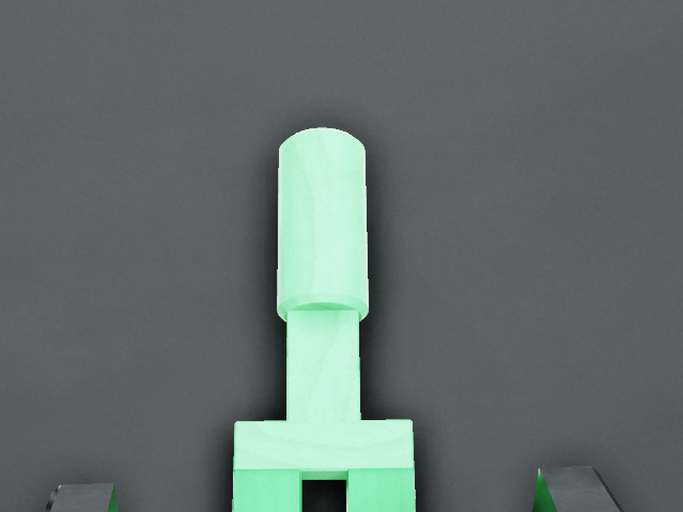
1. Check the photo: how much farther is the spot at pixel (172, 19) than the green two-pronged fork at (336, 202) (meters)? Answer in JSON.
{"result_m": 0.035}
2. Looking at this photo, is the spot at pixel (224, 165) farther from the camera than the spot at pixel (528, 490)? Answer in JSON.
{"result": true}
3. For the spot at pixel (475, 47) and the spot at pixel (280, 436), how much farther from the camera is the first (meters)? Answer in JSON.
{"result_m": 0.043}
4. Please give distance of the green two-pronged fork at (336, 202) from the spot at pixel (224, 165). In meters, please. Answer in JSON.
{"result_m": 0.028}
